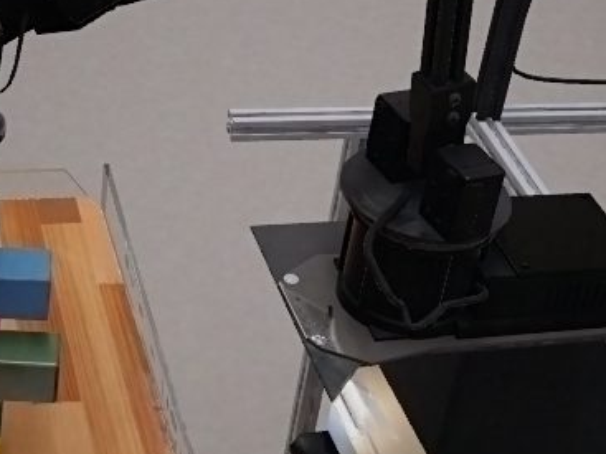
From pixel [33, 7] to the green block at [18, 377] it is 23 cm.
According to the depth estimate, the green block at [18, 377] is 87 cm from the camera.
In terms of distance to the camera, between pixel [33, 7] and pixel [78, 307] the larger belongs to pixel [78, 307].
